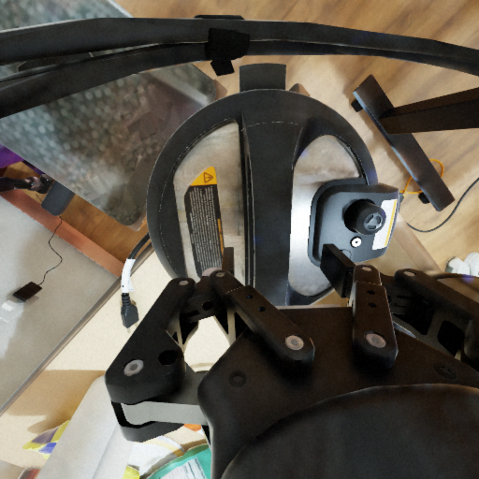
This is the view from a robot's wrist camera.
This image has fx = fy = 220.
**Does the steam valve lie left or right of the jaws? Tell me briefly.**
I'm going with right.

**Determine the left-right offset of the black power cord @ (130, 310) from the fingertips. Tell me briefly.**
Estimate: 177 millimeters left.

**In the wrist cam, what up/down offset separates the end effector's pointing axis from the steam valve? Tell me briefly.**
Target offset 15 millimeters up.

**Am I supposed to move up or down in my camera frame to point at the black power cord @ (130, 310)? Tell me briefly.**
I'd say down.

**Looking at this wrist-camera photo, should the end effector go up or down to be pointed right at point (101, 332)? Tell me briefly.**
Nudge it down.

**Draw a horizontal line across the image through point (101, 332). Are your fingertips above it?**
Yes.

